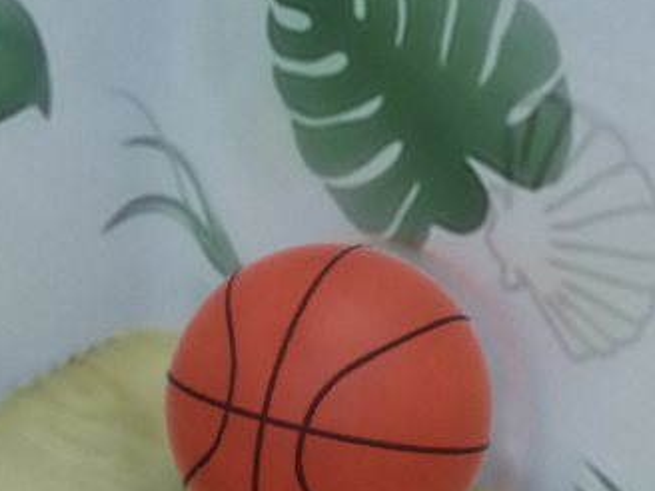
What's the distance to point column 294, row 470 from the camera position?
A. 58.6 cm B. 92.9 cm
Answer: A
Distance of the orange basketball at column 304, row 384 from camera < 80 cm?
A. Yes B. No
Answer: A
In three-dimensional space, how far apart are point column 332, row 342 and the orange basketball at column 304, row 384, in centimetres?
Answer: 1.9 cm
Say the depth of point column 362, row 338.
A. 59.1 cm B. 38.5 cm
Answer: A
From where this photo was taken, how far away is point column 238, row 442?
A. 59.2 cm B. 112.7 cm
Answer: A
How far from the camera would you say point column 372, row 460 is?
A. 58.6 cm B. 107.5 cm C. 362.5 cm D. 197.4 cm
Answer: A
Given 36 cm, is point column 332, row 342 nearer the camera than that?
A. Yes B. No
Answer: B
